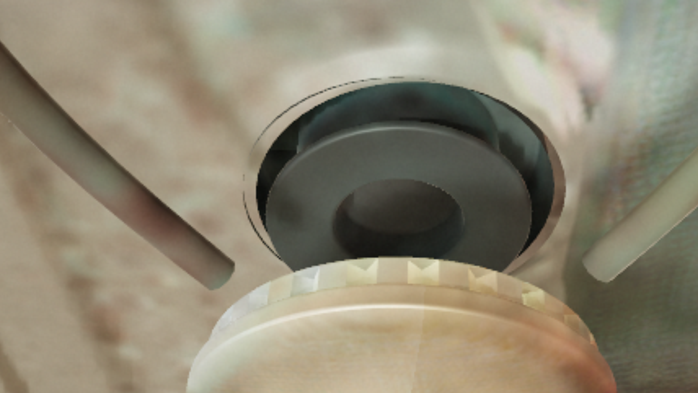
i need the depth for the point at column 251, row 61
Use a full sentence.
Looking through the camera, the point at column 251, row 61 is about 14.7 cm away.
Compare the depth of the point at column 382, row 141 and the point at column 136, row 229; which is closer to the camera? Use a full sentence.
Of the point at column 382, row 141 and the point at column 136, row 229, nearest the camera position is the point at column 136, row 229.
Which of the point at column 553, row 282 and the point at column 393, row 31 is at the greater distance from the camera? Use a full sentence.
For the point at column 553, row 282 versus the point at column 393, row 31, the deeper object is the point at column 553, row 282.
Distance of the point at column 106, row 62 from the lens? Use a full sentence.
Seen from the camera, the point at column 106, row 62 lies at a depth of 14.8 cm.
please estimate depth for the point at column 587, row 44
Use a full sentence.
The photo places the point at column 587, row 44 at a depth of 14.1 cm.
distance from the point at column 382, row 141 to the point at column 251, row 61? Use a full sentence.
The Euclidean distance from the point at column 382, row 141 to the point at column 251, row 61 measures 2.7 cm.
Please compute the straight-line distance between the point at column 136, row 229 and the point at column 553, row 282. Use a full sentence.
The real-world distance between the point at column 136, row 229 and the point at column 553, row 282 is approximately 10.6 cm.
